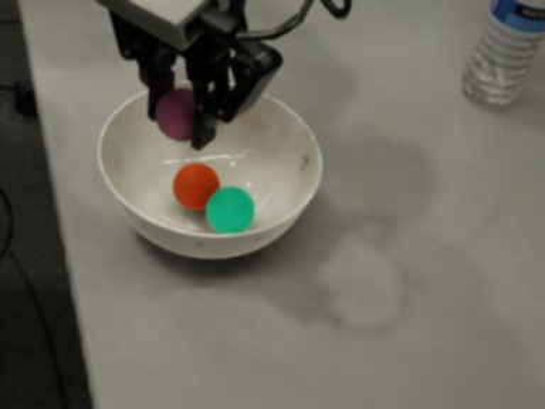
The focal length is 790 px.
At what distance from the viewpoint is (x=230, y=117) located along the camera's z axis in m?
0.528

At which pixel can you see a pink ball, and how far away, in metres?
[179,111], 0.562 metres

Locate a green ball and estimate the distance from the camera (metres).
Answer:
[229, 205], 0.627 metres

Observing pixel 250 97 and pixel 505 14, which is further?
pixel 505 14

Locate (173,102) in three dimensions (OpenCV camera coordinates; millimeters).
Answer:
(-71, -73, 564)

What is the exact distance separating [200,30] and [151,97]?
185 millimetres

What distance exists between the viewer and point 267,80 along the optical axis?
0.513 metres

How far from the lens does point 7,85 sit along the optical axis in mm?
1826

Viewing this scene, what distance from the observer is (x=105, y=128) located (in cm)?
62.4

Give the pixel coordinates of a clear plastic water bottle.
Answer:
[484,81]

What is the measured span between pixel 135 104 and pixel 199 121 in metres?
0.121

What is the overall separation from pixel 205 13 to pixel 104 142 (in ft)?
0.845

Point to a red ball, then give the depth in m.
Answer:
[199, 188], 0.644 m

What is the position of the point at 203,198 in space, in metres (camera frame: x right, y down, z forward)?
(-0.057, -0.005, 0.647)

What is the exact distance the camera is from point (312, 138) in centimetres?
65.0

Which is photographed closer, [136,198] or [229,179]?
[136,198]

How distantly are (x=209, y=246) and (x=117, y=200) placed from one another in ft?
0.254

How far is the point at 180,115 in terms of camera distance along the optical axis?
22.15 inches

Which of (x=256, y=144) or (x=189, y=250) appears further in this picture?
(x=256, y=144)

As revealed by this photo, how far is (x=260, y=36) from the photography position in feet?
1.243

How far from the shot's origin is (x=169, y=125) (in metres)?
0.567
